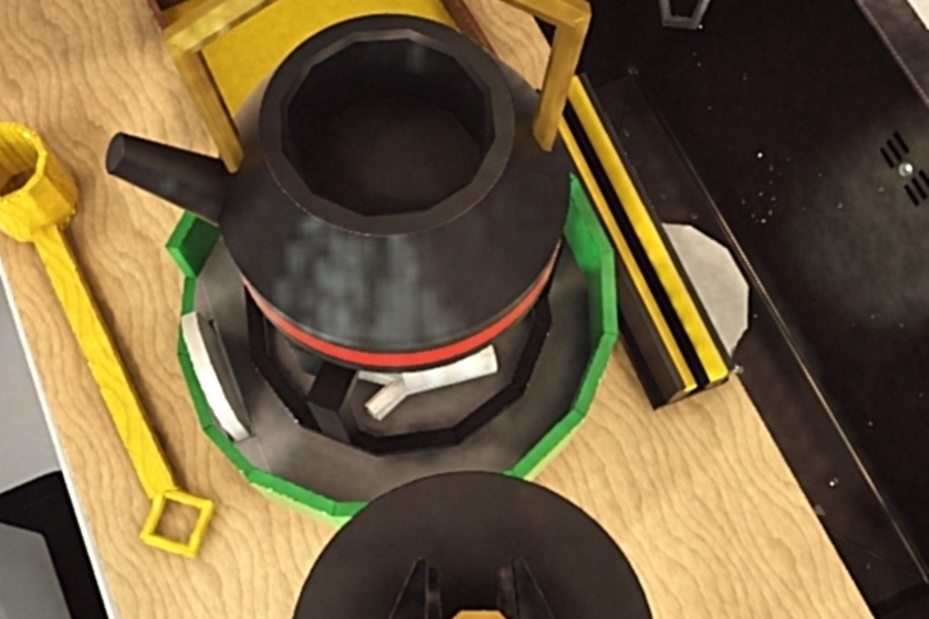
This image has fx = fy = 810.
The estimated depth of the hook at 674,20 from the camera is 458 millimeters.
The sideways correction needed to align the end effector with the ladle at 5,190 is 203 millimeters to the left.
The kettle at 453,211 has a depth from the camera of 195 millimeters.
